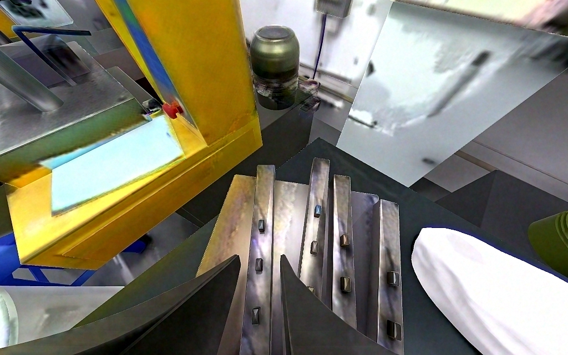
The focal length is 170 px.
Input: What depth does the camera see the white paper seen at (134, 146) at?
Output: Close to 39.5 centimetres.
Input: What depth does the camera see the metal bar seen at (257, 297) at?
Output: Close to 11.2 centimetres.
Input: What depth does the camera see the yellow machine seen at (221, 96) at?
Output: Close to 34.4 centimetres.
